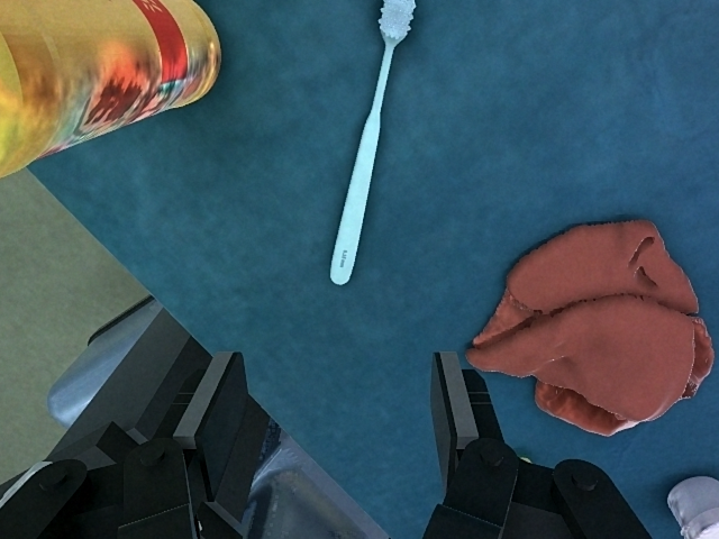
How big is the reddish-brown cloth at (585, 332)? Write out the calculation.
Physical span ≈ 14.4 cm
Edges: (535, 249), (640, 422)
Span in pixels = √((640 − 535)² + (422 − 249)²) = 202 px
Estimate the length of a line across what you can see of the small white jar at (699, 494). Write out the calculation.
Physical span ≈ 3.0 cm
Edges: (694, 477), (705, 510)
Span in pixels = √((705 − 694)² + (510 − 477)²) = 35 px
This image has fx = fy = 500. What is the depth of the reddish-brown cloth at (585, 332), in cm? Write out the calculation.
Distance from the camera = focal length × physical span / span in pixels = 500 × 14.4 / 202 = 35.6 cm
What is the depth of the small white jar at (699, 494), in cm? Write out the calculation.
Distance from the camera = focal length × physical span / span in pixels = 500 × 3.0 / 35 = 42.9 cm
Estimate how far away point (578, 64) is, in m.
0.29
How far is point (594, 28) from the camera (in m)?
0.28
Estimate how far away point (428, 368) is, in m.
0.39
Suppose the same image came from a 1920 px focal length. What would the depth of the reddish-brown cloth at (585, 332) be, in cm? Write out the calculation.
Distance from the camera = focal length × physical span / span in pixels = 1920 × 14.4 / 202 = 136.9 cm
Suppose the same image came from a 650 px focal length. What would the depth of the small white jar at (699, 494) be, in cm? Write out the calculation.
Distance from the camera = focal length × physical span / span in pixels = 650 × 3.0 / 35 = 55.7 cm
